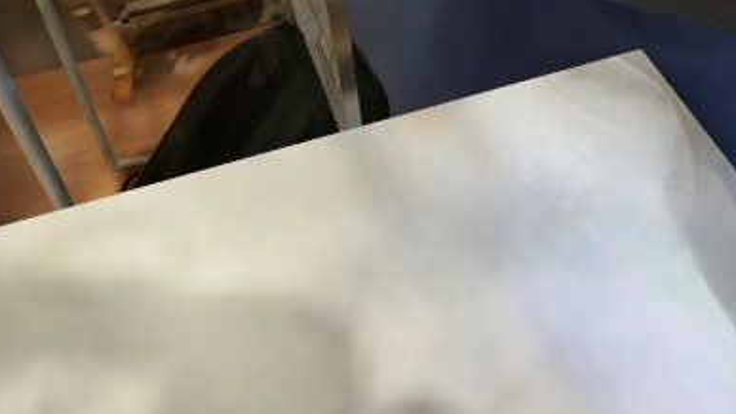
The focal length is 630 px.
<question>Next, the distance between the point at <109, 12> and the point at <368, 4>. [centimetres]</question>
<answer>Close to 73.3 centimetres.</answer>
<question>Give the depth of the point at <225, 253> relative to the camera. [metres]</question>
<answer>I'd estimate 0.466 metres.</answer>
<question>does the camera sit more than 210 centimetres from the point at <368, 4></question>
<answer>nope</answer>
